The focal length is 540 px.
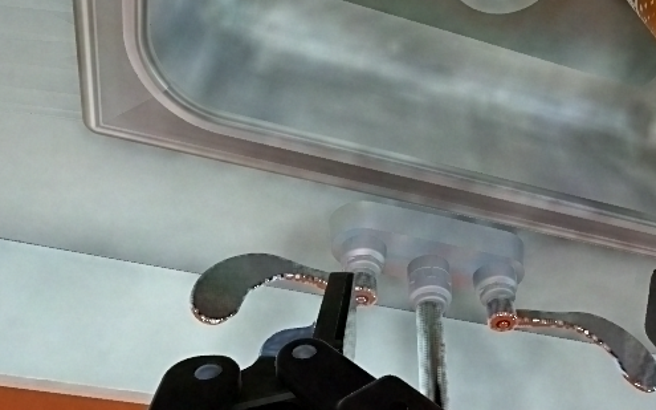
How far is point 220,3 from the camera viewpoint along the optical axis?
0.39 m

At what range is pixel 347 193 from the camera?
0.38 m

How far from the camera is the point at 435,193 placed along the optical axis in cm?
36.9

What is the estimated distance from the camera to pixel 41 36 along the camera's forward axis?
318 mm

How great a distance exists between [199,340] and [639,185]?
358mm

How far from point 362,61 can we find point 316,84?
4.7 centimetres

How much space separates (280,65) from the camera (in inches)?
15.63

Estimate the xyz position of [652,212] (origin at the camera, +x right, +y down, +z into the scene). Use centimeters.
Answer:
(24.4, 0.6, 38.1)

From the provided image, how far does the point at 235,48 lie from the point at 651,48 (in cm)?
32.2

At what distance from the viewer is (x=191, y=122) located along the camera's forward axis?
0.35m

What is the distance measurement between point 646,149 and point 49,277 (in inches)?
19.02

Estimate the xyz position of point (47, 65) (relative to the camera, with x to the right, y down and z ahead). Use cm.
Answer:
(-15.9, -8.0, 33.1)

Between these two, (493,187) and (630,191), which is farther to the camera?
(630,191)

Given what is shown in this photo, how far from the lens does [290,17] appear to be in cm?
40.6

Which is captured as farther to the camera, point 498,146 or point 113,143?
point 498,146

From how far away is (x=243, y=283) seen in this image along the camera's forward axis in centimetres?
32.8

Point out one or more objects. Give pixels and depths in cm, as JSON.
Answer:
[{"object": "faucet spout", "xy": [427, 373], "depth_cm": 32.9}, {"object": "faucet handle", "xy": [229, 287], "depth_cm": 32.2}]

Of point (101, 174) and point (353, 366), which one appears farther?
point (101, 174)
